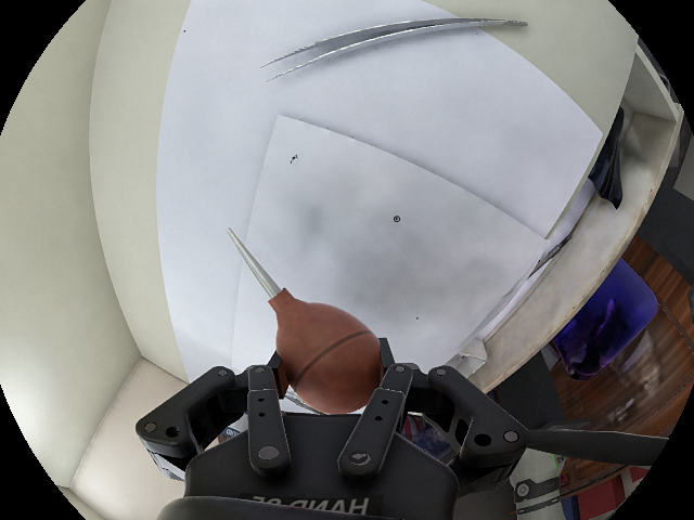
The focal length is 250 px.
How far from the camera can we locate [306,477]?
0.172 feet

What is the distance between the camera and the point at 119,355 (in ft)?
0.95

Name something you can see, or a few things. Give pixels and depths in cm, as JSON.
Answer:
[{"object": "red rubber blower", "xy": [336, 355], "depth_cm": 11.9}, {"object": "metal tweezers", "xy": [488, 22], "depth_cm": 7.7}]

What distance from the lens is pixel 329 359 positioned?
118mm

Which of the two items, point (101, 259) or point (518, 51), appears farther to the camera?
point (101, 259)

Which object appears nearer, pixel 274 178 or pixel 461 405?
pixel 461 405

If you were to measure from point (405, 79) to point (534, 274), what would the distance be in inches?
16.04

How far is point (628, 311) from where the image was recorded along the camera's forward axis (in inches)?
19.26

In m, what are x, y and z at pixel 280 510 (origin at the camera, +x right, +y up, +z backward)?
(-0.010, -0.039, -0.025)

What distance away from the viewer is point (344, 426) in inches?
2.96

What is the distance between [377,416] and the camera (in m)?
0.07

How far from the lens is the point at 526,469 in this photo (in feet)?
1.10

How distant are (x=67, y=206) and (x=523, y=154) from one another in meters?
0.40

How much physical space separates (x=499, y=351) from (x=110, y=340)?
687 mm

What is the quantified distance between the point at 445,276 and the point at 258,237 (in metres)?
0.14

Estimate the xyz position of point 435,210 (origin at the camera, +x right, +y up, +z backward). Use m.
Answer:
(0.055, 0.031, -0.149)

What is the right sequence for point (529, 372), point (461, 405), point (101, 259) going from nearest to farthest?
point (461, 405)
point (101, 259)
point (529, 372)

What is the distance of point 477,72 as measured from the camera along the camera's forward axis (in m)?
0.10
